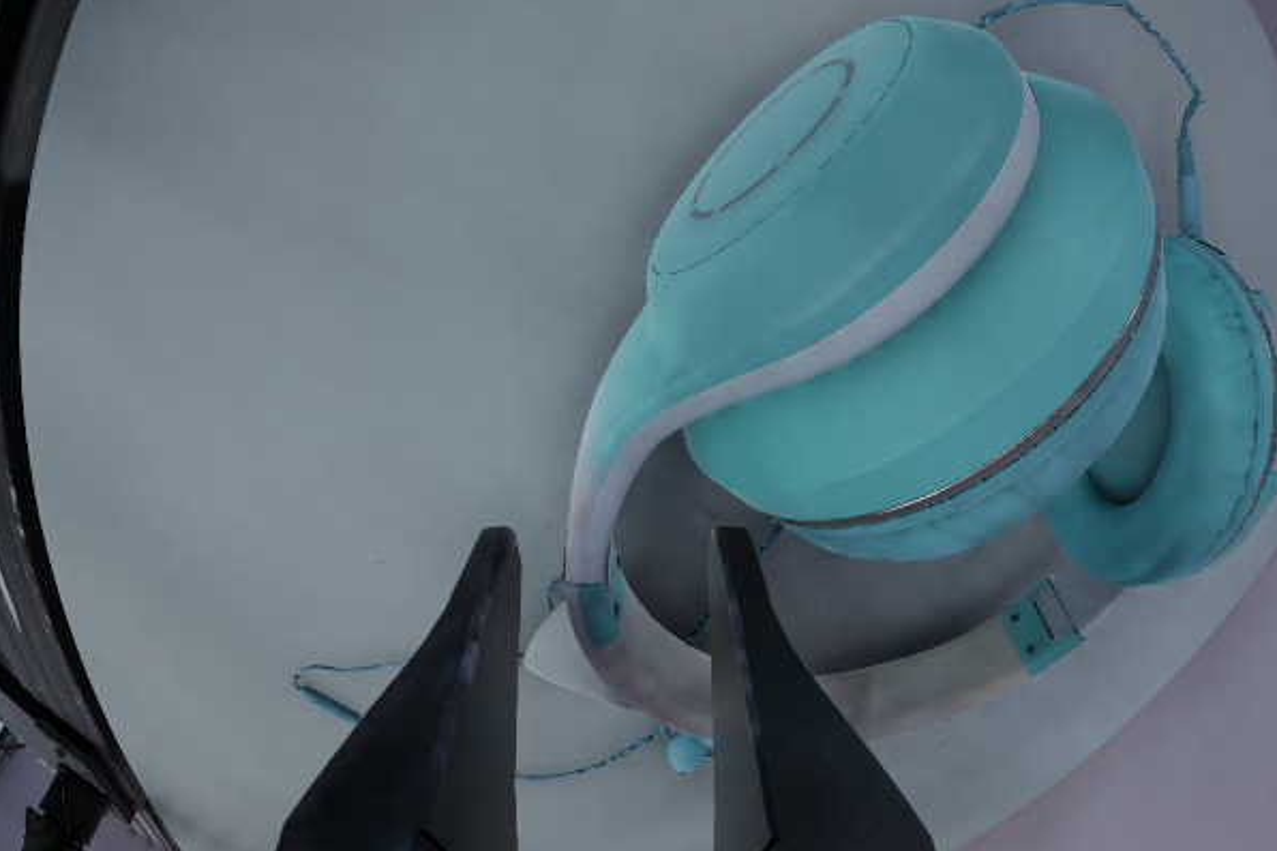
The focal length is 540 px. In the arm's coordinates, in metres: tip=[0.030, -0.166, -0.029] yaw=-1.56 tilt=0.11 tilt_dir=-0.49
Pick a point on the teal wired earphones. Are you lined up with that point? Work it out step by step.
Teal wired earphones: at (1188, 166)
Going straight down, the gripper lands at: (615, 506)
Offset right in the image ≈ 0.134 m
Offset up in the image ≈ 0.107 m
Image right, in the arm's axes = (cos(yaw), sin(yaw)) = (cos(-1.56), sin(-1.56)) = (0.011, -1.000)
Image up, in the arm's axes = (-sin(yaw), cos(yaw)) = (1.000, 0.011)
Move = offset right · image right + offset up · image up = 0.134 · (0.011, -1.000) + 0.107 · (1.000, 0.011) = (0.108, -0.133) m
New position = tip + move = (0.030, -0.166) + (0.108, -0.133) = (0.138, -0.299) m
Length of the move = √(0.108² + (-0.133)²) = 0.171 m
Lined up (within 0.02 m)? 0.171 ≥ 0.02, so no
